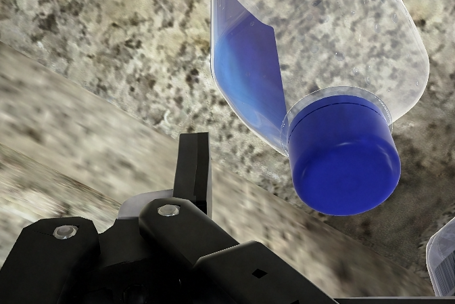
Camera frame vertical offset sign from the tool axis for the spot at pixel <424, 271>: Down
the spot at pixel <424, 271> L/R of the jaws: Right
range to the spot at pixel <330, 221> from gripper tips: 0.270 m
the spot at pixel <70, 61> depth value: 0.351 m
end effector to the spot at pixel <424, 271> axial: 0.231 m
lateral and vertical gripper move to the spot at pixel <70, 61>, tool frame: Left by 0.118 m, then down by 0.031 m
